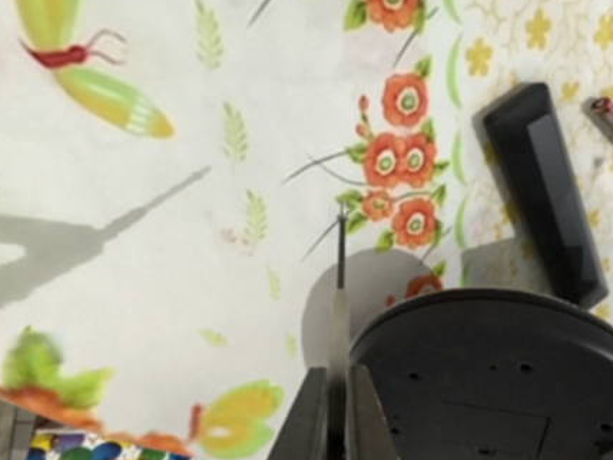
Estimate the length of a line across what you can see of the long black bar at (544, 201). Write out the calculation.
Physical span ≈ 3.9 cm
Edges: (517, 211), (579, 190)
Span in the image = √((579 - 517)² + (211 - 190)²) = 65 px
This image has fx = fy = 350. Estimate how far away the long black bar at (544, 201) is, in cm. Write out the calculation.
Distance from the camera = focal length · physical span / span in the image = 350 · 3.9 / 65 = 21.0 cm
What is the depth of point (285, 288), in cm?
20.1
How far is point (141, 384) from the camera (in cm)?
19.7
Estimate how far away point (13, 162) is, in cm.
15.1
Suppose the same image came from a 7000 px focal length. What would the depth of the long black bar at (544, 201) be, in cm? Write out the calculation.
Distance from the camera = focal length · physical span / span in the image = 7000 · 3.9 / 65 = 420.0 cm
